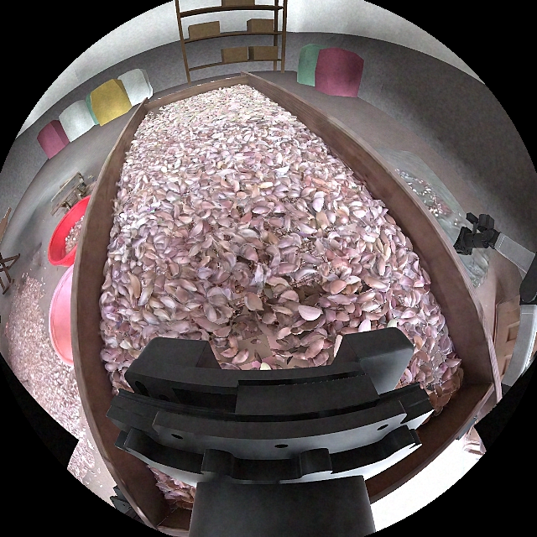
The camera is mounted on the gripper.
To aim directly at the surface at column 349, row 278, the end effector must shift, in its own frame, up.
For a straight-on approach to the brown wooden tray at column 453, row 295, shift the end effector 0.25m right and 0.03m up.
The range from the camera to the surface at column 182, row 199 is 0.30m.
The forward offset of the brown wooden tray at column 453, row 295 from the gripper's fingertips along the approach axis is 0.05m.
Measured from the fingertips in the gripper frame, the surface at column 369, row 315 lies 0.11m right, 0.01m up and 0.07m forward.
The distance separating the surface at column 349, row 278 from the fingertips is 0.14m.
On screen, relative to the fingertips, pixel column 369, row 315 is higher.
